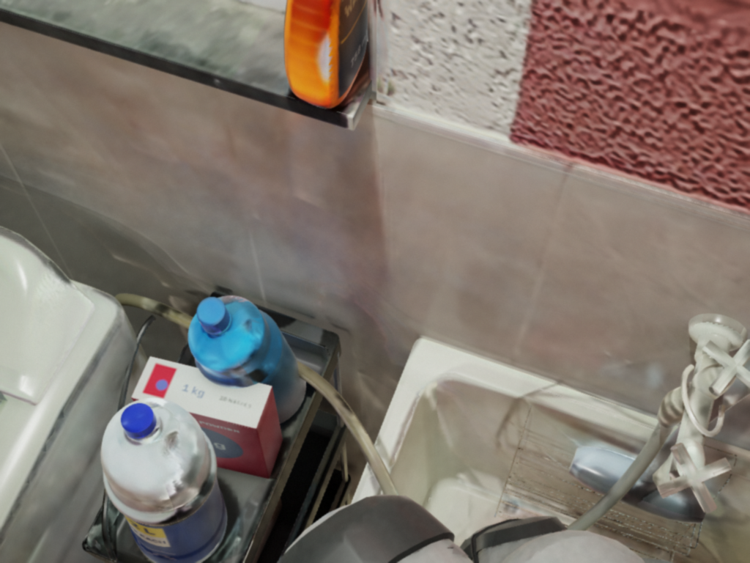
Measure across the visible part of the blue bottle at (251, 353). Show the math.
Real span ≈ 8.6 cm
Edge pixels: (227, 387), (276, 322)
Span in the image = √((276 - 227)² + (387 - 322)²) = 81 px
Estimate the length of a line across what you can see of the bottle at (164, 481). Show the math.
Real span ≈ 10.5 cm
Edge pixels: (107, 493), (216, 471)
Span in the image = √((216 - 107)² + (493 - 471)²) = 111 px
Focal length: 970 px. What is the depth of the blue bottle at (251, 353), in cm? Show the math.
Distance from the camera = focal length · real span / span in the image = 970 · 8.6 / 81 = 103.0 cm
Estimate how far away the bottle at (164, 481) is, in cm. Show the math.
Distance from the camera = focal length · real span / span in the image = 970 · 10.5 / 111 = 91.8 cm
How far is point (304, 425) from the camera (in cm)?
112.1
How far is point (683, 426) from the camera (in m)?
0.836
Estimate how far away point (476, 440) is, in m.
1.223
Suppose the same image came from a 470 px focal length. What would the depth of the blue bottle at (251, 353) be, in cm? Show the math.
Distance from the camera = focal length · real span / span in the image = 470 · 8.6 / 81 = 49.9 cm
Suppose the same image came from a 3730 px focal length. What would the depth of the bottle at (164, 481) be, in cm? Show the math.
Distance from the camera = focal length · real span / span in the image = 3730 · 10.5 / 111 = 352.8 cm
